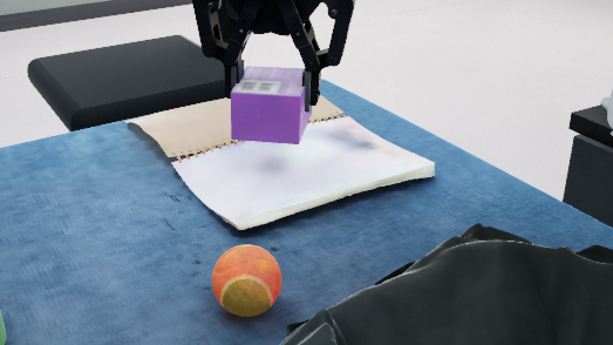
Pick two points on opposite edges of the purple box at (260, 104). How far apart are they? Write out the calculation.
Actual size ≈ 6.2 cm
Endpoints: (231, 103), (304, 106)
Size in pixels = √((304 − 231)² + (106 − 103)²) = 73 px
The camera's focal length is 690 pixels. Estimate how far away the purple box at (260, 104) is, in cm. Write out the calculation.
Depth = focal length × actual size ÷ size in pixels = 690 × 6.2 ÷ 73 = 58.6 cm
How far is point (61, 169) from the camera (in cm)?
66.9
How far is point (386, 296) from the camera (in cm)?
34.2
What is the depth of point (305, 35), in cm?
56.8
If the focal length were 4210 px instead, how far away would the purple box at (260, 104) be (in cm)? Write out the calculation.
Depth = focal length × actual size ÷ size in pixels = 4210 × 6.2 ÷ 73 = 357.6 cm
